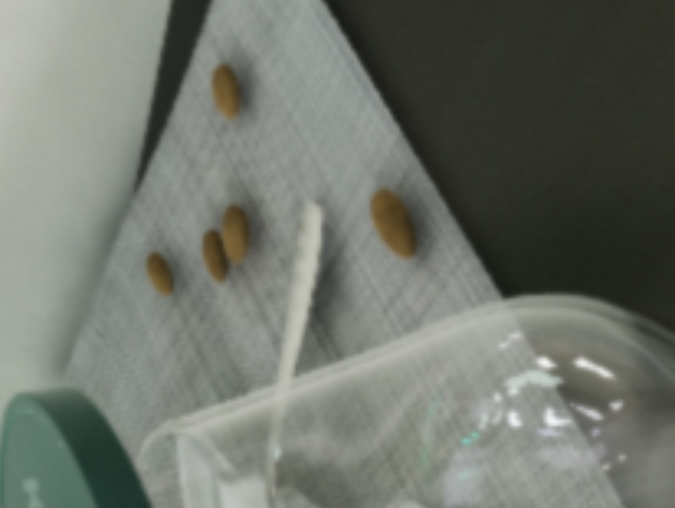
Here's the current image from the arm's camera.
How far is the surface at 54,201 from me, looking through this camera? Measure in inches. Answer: Approximately 18.8 inches
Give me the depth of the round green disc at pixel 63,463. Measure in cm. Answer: Approximately 15.7 centimetres
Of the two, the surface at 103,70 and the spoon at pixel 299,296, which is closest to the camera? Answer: The spoon at pixel 299,296
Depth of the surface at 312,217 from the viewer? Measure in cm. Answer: Approximately 34.7 centimetres
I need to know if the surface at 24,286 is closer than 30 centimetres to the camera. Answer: No
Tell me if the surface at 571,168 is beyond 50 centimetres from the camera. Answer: No
